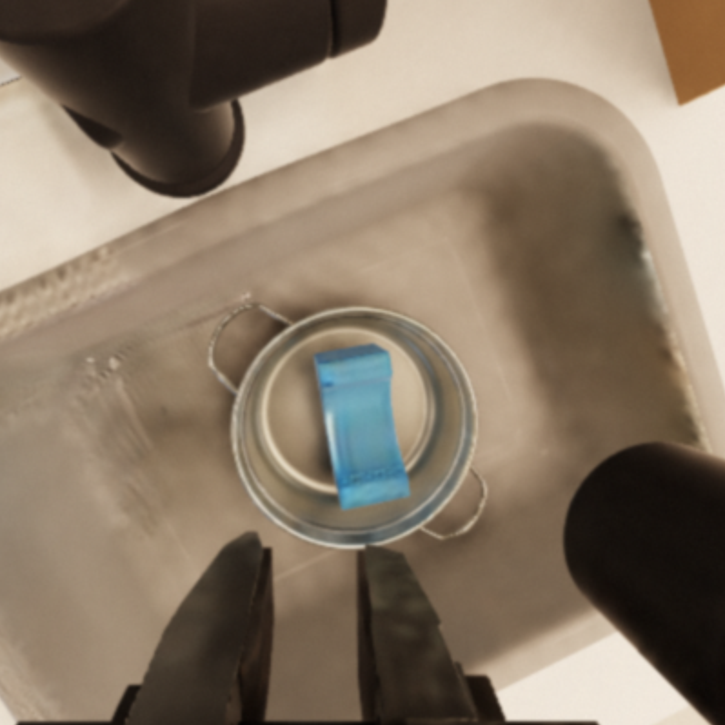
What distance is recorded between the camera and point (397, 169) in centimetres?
11.0

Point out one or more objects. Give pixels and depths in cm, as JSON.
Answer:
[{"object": "blue block", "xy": [347, 373], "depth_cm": 15.6}, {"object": "silver metal pot", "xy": [280, 436], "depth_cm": 18.6}]

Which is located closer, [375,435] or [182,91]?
[182,91]

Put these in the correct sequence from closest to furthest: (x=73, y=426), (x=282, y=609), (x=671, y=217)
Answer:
(x=671, y=217), (x=73, y=426), (x=282, y=609)

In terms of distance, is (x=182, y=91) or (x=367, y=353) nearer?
(x=182, y=91)

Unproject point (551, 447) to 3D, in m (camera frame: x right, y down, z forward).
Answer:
(0.091, 0.040, 0.207)

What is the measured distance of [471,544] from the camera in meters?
0.19

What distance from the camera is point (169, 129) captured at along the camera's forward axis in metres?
0.07

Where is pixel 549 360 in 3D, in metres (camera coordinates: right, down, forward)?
(0.085, -0.002, 0.192)

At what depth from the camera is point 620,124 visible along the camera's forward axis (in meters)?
0.12

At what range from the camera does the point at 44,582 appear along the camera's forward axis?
12.7 centimetres

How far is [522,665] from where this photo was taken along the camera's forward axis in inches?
5.67

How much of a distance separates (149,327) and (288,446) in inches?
3.19

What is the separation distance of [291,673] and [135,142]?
7.34 inches

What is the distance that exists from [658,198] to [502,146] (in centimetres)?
4.8

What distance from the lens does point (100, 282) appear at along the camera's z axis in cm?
9.9

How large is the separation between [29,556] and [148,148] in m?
0.14

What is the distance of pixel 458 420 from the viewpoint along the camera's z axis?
0.580 ft
